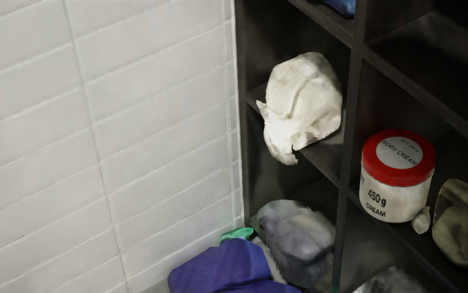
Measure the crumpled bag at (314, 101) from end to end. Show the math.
True size ~ 12.6 cm
Endpoints: (264, 124), (342, 89)
Apparent size = sqrt((342 - 264)**2 + (124 - 89)**2) = 85 px
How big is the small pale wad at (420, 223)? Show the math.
True size ~ 3.2 cm
Endpoints: (420, 209), (420, 233)
Apparent size = 233 - 209 = 24 px
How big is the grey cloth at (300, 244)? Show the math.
True size ~ 16.5 cm
Endpoints: (277, 200), (319, 280)
Apparent size = sqrt((319 - 277)**2 + (280 - 200)**2) = 90 px
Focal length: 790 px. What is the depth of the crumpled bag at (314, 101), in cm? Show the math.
Depth = focal length * true size / apparent size = 790 * 12.6 / 85 = 117.1 cm
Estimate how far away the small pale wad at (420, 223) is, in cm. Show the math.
Depth = focal length * true size / apparent size = 790 * 3.2 / 24 = 105.3 cm
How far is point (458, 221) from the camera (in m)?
0.996
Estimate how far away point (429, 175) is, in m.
0.994
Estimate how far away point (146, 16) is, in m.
1.069
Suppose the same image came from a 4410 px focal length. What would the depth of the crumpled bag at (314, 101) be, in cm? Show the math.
Depth = focal length * true size / apparent size = 4410 * 12.6 / 85 = 653.7 cm
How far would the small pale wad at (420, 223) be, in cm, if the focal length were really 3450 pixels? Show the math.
Depth = focal length * true size / apparent size = 3450 * 3.2 / 24 = 460.0 cm
